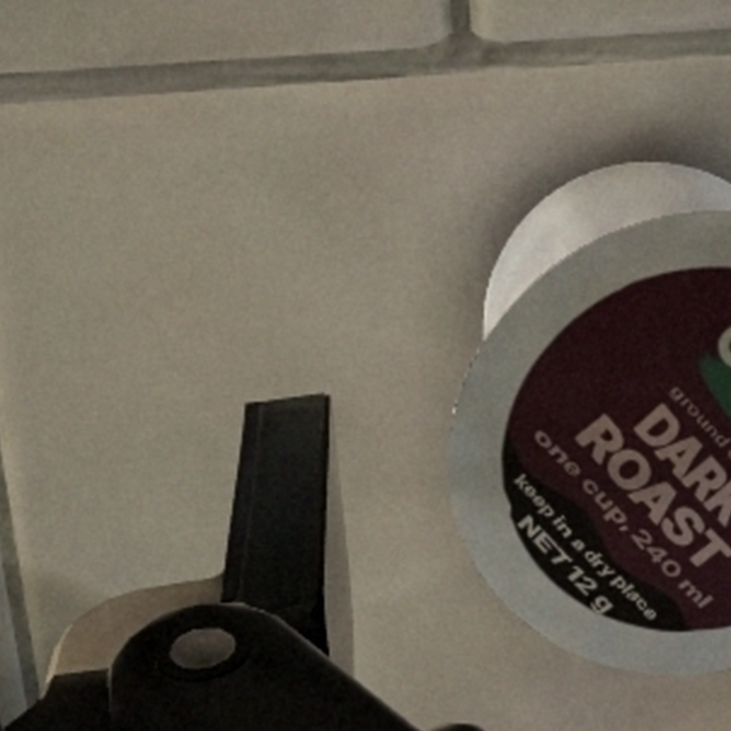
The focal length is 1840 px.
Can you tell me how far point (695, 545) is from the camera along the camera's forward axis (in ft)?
0.609

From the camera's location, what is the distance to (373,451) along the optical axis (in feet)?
0.761

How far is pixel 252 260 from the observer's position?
0.222 metres

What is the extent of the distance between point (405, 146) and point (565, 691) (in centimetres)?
7.8

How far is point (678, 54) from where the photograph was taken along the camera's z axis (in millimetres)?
214

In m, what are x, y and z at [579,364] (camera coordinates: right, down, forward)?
(0.021, 0.000, 0.178)

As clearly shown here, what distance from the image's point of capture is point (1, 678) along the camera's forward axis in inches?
9.60

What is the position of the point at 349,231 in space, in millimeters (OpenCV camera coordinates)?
(-2, -16, 221)

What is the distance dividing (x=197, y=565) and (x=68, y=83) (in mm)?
64

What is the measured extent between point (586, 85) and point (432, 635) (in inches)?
2.97

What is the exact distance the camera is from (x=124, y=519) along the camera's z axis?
0.235m

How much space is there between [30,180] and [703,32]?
0.081 m

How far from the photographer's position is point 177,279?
0.223 m

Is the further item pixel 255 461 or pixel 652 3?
pixel 652 3

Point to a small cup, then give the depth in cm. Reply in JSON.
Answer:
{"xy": [635, 492], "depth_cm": 18.3}

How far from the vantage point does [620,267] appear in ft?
0.575

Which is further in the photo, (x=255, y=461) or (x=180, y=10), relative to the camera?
(x=180, y=10)
